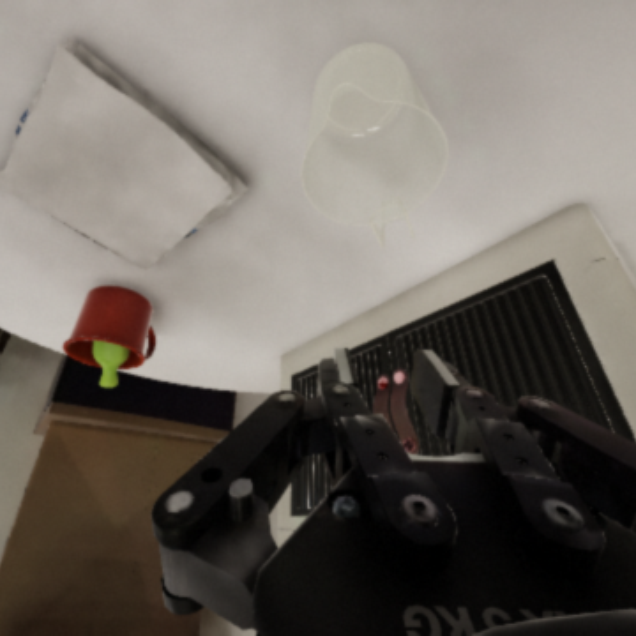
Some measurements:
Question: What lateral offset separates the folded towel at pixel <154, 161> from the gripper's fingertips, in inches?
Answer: left by 5.9

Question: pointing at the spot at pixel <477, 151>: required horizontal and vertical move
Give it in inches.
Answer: right by 4.1; up by 4.5

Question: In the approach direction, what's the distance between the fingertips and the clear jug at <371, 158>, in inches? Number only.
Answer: 5.3

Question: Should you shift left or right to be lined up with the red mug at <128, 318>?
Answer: left

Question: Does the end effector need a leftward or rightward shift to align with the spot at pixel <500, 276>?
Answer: right

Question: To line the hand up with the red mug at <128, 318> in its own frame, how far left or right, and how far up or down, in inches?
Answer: left by 9.7; down by 2.3

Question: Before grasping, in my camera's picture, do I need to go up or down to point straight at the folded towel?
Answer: up

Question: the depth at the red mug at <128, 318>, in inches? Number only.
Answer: 17.0

